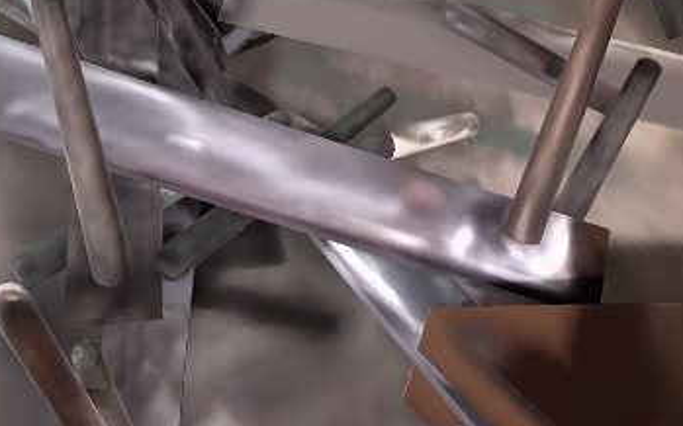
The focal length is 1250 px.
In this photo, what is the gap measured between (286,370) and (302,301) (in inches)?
1.40

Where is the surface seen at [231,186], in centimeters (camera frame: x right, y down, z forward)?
(-4.6, -1.1, 51.8)

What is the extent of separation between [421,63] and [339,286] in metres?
0.114

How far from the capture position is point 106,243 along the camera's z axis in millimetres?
490

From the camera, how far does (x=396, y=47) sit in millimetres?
581

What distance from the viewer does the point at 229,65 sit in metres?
0.668

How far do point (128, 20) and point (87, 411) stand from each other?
0.263 m

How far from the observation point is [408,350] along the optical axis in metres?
0.529

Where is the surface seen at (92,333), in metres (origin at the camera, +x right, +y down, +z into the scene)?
(-0.119, 0.058, 0.594)

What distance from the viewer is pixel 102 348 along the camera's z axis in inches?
22.99

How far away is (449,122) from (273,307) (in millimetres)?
124

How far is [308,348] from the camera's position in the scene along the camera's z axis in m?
0.592

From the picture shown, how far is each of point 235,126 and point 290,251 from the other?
10.5 centimetres

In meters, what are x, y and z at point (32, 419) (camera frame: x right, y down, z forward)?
(-0.143, 0.096, 0.574)

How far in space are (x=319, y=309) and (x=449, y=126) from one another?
0.109 meters

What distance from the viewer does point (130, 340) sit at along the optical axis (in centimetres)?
58.6

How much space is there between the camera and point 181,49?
0.546 meters

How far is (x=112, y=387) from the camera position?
1.506 ft
